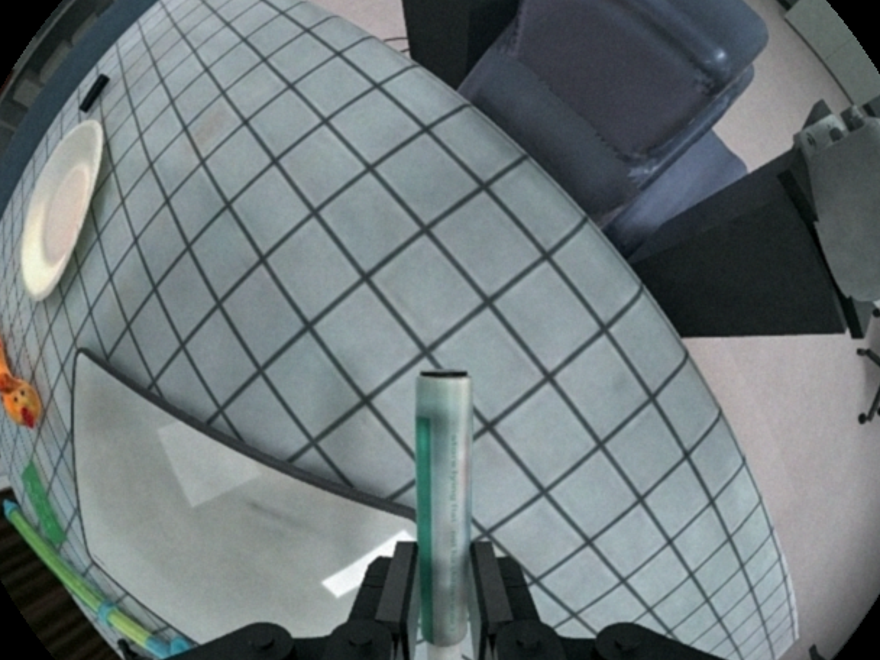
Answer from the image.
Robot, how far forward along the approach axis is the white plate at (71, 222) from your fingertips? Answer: 8.4 centimetres
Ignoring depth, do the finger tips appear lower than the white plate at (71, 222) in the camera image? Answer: yes
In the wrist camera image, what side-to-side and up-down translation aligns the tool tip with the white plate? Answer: 33.4 centimetres to the left and 17.3 centimetres up
